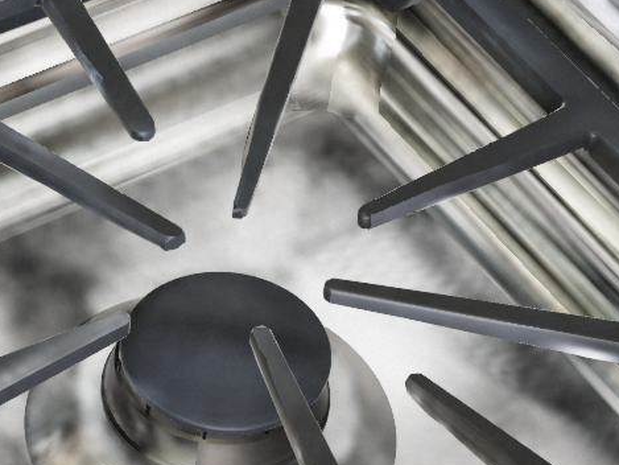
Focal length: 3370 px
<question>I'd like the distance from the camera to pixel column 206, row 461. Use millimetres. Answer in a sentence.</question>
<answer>From where the picture was taken, pixel column 206, row 461 is about 1003 millimeters away.</answer>
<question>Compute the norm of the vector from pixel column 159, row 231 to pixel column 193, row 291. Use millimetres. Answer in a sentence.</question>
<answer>Taking depth into account, pixel column 159, row 231 and pixel column 193, row 291 are 37 millimeters apart.</answer>
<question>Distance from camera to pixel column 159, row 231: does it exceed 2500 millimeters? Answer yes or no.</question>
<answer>No.</answer>
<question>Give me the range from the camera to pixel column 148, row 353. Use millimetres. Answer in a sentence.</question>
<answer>Measured from the camera, pixel column 148, row 353 is 1010 millimeters away.</answer>
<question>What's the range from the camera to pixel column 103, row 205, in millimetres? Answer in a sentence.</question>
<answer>The camera's distance to pixel column 103, row 205 comes out to 1005 millimeters.</answer>
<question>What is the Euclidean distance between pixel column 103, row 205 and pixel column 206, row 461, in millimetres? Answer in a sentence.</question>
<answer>As the crow flies, pixel column 103, row 205 to pixel column 206, row 461 is 82 millimeters.</answer>
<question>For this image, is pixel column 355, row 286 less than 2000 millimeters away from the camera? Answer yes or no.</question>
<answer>Yes.</answer>
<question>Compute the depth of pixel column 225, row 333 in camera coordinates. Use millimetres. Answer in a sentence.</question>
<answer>From the viewpoint of this photo, pixel column 225, row 333 is 1018 millimeters away.</answer>
